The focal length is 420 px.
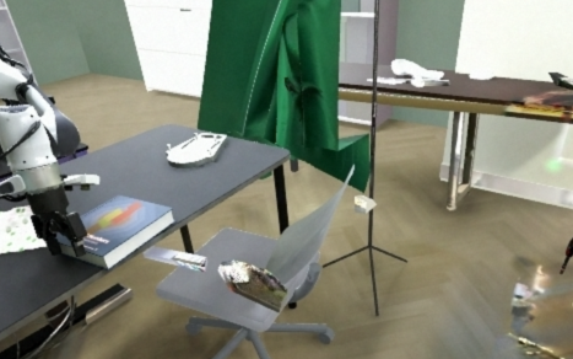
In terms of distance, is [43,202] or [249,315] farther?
[249,315]

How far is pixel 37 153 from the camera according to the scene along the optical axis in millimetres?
960

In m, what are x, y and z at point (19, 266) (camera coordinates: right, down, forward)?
(-0.650, 0.213, 1.061)

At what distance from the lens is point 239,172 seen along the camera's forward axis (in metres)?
1.454

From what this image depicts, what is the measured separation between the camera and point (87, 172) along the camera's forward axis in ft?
5.034

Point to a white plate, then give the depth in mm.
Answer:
(196, 146), 1627 mm

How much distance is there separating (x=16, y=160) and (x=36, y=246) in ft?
0.945

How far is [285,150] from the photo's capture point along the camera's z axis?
63.04 inches

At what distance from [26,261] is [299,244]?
67.4 cm

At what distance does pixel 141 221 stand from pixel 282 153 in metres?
0.618

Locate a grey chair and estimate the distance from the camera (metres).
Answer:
[301, 242], 1.129 metres

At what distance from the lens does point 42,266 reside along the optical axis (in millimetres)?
1054

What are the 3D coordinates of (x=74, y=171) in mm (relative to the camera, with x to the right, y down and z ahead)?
(-746, -20, 1551)

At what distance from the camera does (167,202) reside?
1301mm

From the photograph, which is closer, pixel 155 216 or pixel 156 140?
pixel 155 216

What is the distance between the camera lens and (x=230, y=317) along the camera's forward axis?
128.8 centimetres

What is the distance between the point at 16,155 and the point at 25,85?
24.7cm

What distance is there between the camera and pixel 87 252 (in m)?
1.030

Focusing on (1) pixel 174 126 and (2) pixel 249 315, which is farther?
(1) pixel 174 126
